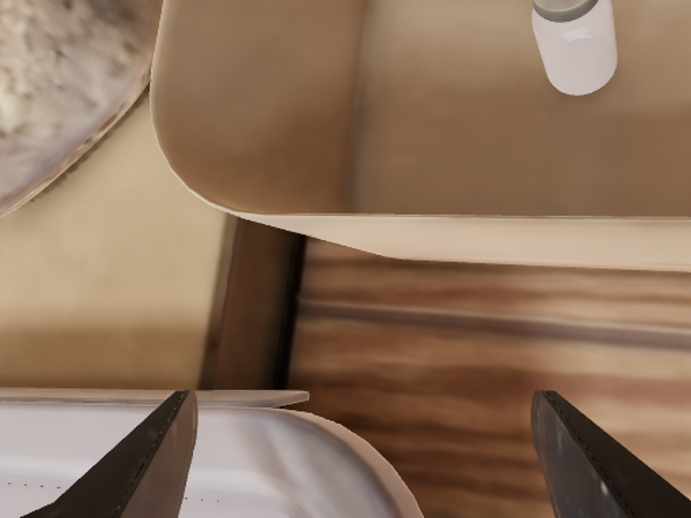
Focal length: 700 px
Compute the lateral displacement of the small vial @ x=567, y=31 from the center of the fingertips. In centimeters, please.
Right by 6.2 cm.
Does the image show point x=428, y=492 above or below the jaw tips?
Below.
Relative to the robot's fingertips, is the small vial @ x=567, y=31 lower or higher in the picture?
Higher.
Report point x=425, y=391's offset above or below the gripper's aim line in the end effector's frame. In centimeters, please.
Down by 8.2 cm.
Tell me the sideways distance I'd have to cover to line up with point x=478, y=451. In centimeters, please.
Right by 4.1 cm.
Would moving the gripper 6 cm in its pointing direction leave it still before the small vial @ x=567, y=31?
Yes.
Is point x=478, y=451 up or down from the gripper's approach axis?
Down.
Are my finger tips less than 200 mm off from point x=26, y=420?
Yes.
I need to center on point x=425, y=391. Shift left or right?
Right.
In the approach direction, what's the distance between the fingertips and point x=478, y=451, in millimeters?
107 mm.
